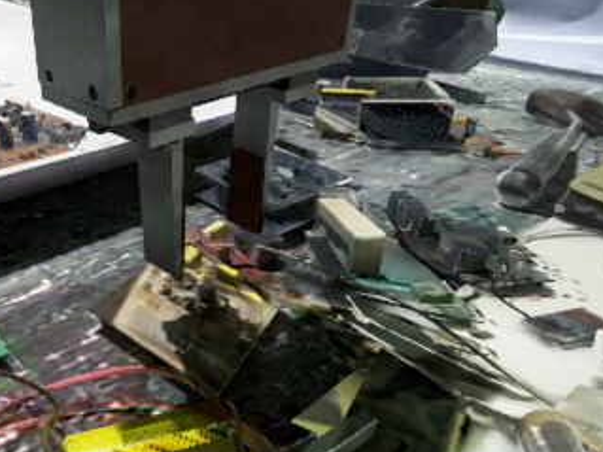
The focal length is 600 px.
Input: Given the point at <588, 67> and the small dark flat plate at pixel <585, 328>, return the one farther from the camera.
[A] the point at <588, 67>
[B] the small dark flat plate at pixel <585, 328>
Output: A
Input: Given the point at <343, 394> and the point at <271, 214>, return the one farther from the camera.
[A] the point at <271, 214>
[B] the point at <343, 394>
Output: A
Input: Given the point at <380, 233> and the point at <165, 432>, return the one farther from the camera.
[A] the point at <165, 432>
[B] the point at <380, 233>
Output: B
Input: Given the point at <579, 288> and the point at <416, 354>, return the one farther from the camera.
[A] the point at <416, 354>
[B] the point at <579, 288>
Output: B
Input: Quick check: how far is the small dark flat plate at pixel <585, 328> from the point at <343, 394>?
[A] 0.142 metres
[B] 0.046 metres
[C] 0.026 metres
[D] 0.081 metres
Output: A
